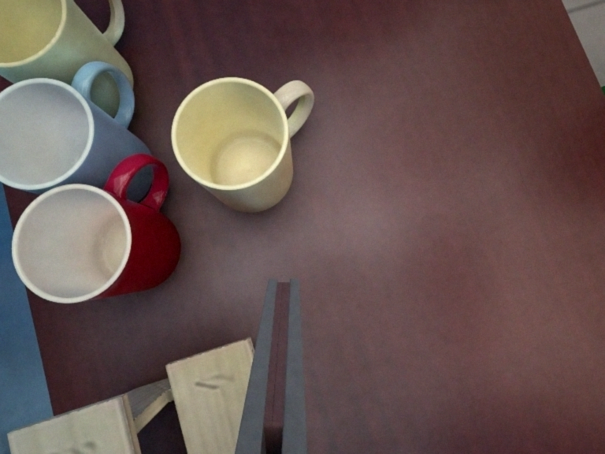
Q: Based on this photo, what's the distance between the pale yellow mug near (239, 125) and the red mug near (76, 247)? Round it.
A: Straight line: 17 cm.
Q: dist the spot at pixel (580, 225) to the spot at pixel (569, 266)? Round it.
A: I get 4 cm.
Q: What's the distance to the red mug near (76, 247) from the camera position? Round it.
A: Roughly 28 cm.
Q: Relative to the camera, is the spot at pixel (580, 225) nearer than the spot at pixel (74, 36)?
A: No
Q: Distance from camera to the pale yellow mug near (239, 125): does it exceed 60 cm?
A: No
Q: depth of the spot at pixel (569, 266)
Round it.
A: Depth: 31 cm.
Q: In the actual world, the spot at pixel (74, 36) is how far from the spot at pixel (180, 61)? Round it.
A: Close to 10 cm.
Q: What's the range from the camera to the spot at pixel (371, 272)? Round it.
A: 31 cm or so.
